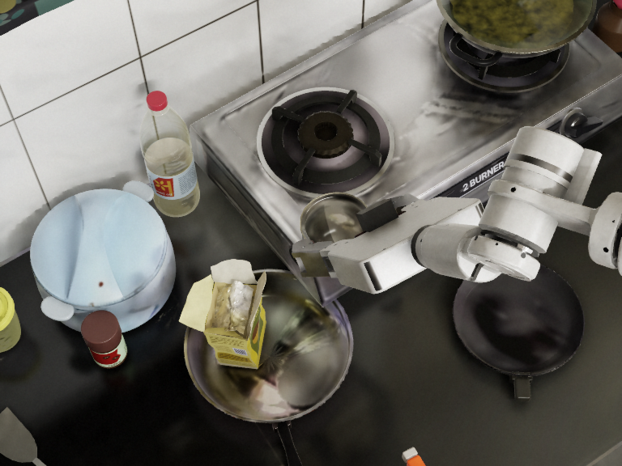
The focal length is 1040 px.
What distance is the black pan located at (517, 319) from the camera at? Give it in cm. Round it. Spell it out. One hundred fifty-nine centimetres.
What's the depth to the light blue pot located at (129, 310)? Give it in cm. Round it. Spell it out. One hundred fifty-three centimetres.
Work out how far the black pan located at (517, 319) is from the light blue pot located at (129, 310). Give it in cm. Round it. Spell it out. Fifty-nine centimetres.
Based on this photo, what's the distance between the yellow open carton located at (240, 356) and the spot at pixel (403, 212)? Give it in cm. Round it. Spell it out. Forty-one centimetres.
